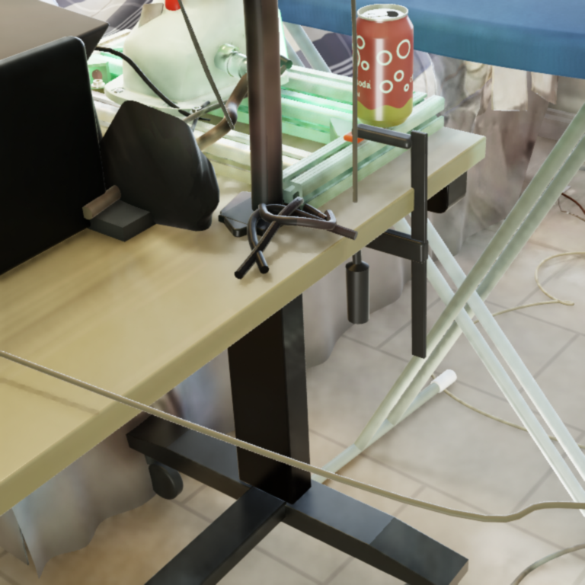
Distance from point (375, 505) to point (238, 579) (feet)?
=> 0.9 feet
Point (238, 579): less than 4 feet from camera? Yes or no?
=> no
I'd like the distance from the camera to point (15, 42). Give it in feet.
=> 3.4 feet
